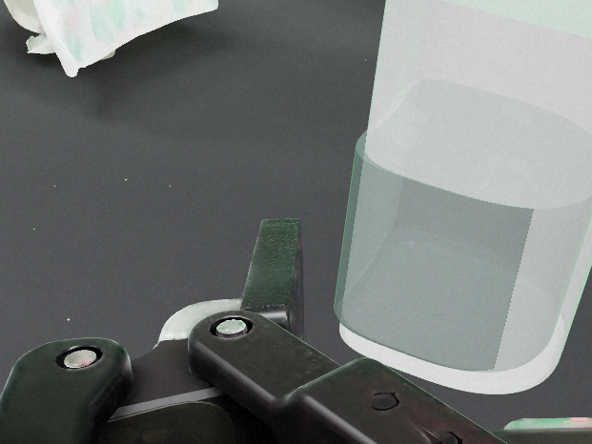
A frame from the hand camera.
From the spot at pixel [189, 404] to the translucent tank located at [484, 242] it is 14.7 cm.
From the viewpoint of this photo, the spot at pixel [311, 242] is 33.9 cm away.
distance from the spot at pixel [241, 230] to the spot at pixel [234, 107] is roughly 10.4 cm
